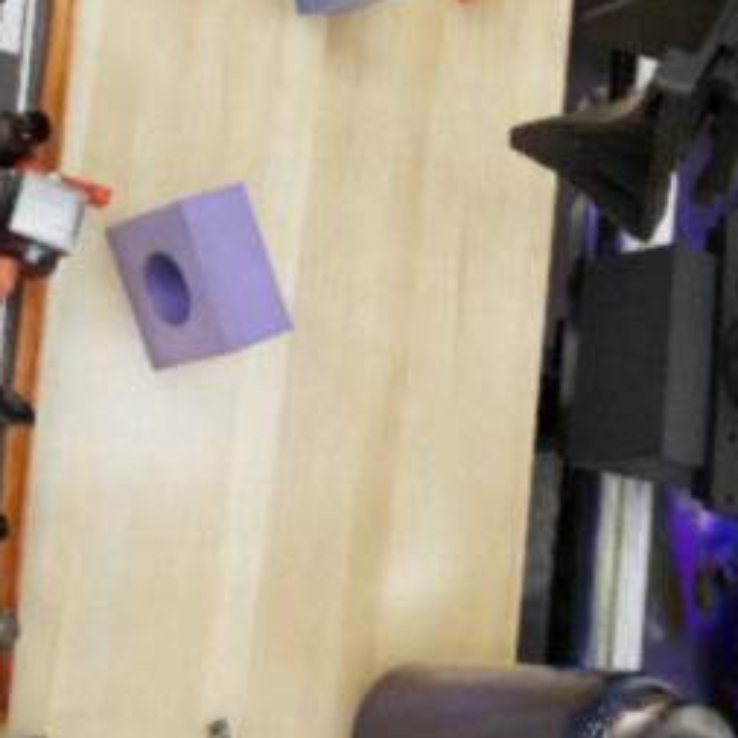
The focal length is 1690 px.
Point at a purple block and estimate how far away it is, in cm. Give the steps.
Location: (211, 240)
Opposite edges: (172, 202), (225, 355)
Size in the image = √((225 - 172)² + (355 - 202)²) = 162 px
Real size ≈ 7.5 cm
Depth = focal length × real size / size in the image = 1690 × 7.5 / 162 = 78.2 cm
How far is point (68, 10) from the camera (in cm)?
81.2
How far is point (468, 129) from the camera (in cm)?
98.5
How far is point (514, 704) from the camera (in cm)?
78.5
